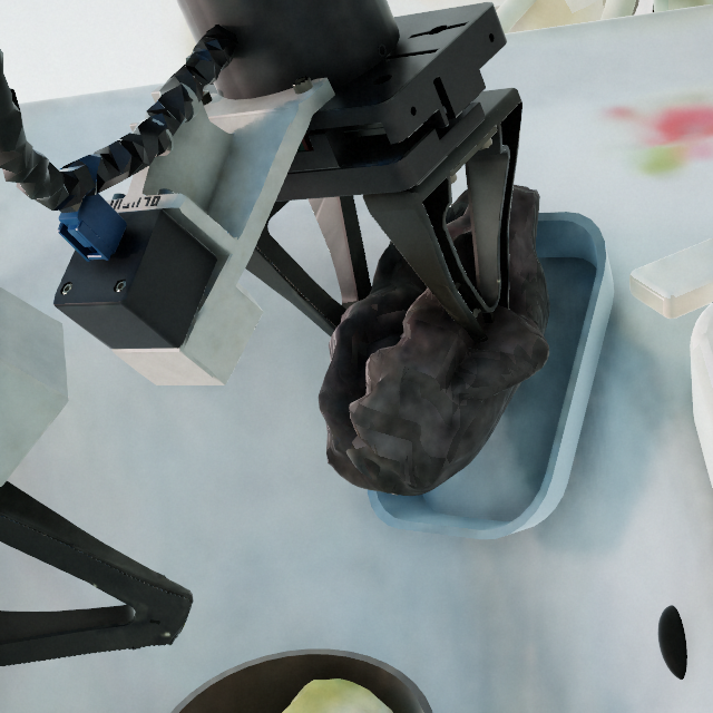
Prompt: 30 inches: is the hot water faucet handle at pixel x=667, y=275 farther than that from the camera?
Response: no

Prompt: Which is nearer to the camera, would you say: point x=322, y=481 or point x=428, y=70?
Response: point x=428, y=70

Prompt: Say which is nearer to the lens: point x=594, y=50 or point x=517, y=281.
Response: point x=517, y=281

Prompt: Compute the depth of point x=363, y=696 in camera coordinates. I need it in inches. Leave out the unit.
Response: 21

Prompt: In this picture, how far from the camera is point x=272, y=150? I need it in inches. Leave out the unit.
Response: 20

